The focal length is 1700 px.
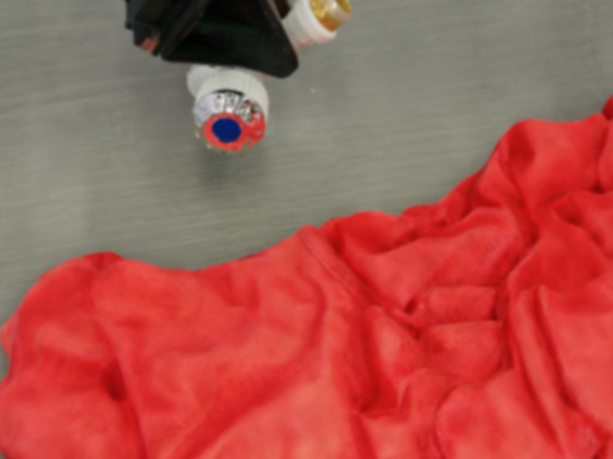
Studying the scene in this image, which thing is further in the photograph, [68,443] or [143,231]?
[143,231]

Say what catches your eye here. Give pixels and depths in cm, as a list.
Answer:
- white water faucet [241,101]: 86.9 cm
- red cloth [567,298]: 83.6 cm

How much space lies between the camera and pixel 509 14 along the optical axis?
1.01 metres

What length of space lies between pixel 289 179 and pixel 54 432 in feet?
0.67

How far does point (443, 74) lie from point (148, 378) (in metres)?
0.28

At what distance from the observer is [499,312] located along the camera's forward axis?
0.85 meters

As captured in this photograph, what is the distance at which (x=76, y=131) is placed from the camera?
0.97 meters

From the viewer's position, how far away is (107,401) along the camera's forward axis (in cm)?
83.4

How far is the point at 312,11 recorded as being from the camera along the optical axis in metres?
0.89

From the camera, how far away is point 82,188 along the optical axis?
946 millimetres

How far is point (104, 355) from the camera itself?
841 millimetres

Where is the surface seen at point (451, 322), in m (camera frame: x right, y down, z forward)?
(0.073, 0.047, 0.850)

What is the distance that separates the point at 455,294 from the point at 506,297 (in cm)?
2.6

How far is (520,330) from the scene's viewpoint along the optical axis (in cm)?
81.8

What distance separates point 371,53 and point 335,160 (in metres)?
0.09

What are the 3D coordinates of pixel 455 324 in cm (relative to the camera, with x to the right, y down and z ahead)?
(7.4, 4.7, 83.6)
